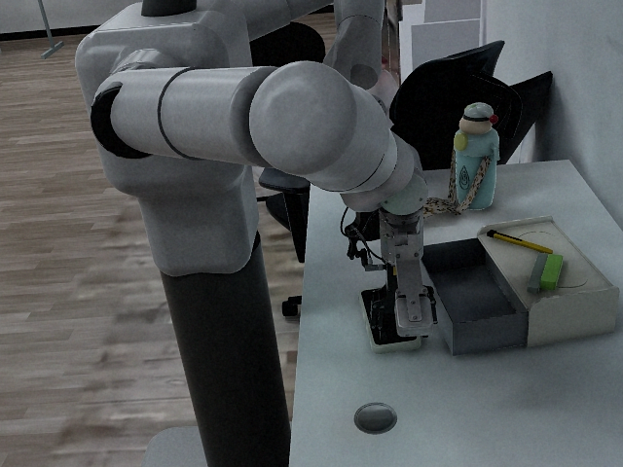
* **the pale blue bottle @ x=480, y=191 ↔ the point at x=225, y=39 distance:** 26.9 in.
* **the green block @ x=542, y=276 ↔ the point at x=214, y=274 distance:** 19.5 in.
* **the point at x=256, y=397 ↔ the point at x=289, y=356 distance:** 41.5 in.
